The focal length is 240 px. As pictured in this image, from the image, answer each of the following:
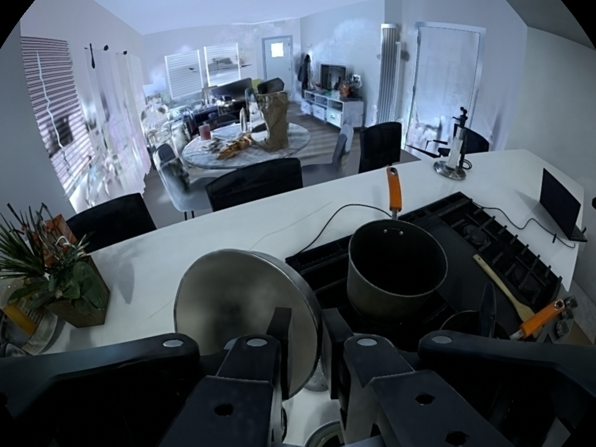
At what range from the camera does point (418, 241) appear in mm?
457

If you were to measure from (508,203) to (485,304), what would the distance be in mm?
852

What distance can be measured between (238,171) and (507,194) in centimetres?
128.5

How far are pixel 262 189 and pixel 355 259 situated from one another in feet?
2.115

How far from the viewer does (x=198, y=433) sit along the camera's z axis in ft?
0.056

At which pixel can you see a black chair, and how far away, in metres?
[372,145], 1.298 metres

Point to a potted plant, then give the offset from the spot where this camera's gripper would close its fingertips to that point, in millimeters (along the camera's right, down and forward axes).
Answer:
[85,291], offset (-450, 98, 249)

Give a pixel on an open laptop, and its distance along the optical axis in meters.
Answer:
(566, 212), 0.573 meters

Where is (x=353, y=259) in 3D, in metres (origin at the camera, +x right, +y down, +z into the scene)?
(0.112, 0.073, 0.472)

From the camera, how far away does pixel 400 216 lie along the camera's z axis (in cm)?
69.7

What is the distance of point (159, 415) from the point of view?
3.9 cm

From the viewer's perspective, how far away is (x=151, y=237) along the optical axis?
0.682 m

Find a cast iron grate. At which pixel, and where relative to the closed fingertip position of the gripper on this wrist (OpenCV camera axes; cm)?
(310,270), offset (2.5, 6.2, 44.3)

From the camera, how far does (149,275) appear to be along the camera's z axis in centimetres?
56.3

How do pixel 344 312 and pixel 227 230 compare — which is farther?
pixel 227 230

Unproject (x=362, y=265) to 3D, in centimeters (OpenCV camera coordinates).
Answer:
(14.7, 9.5, 52.4)

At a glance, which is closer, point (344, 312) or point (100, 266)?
point (344, 312)

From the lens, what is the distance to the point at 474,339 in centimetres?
4.3

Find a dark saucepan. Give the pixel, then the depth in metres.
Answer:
[410,258], 0.487 metres

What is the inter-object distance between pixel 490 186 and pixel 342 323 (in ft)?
4.161

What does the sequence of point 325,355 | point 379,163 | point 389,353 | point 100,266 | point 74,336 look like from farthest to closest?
point 379,163 → point 100,266 → point 74,336 → point 325,355 → point 389,353

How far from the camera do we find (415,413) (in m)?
0.020
